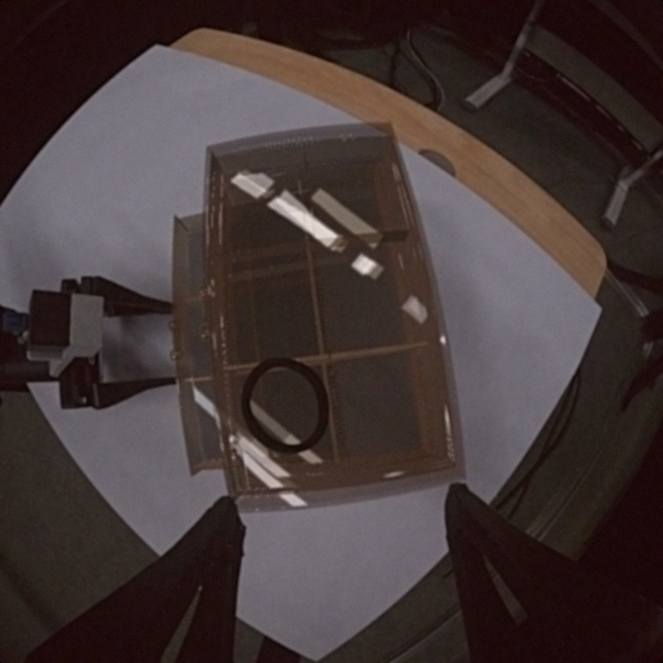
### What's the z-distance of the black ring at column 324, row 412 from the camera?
151 mm

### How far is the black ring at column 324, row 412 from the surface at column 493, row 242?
245 mm

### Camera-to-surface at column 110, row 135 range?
322 mm

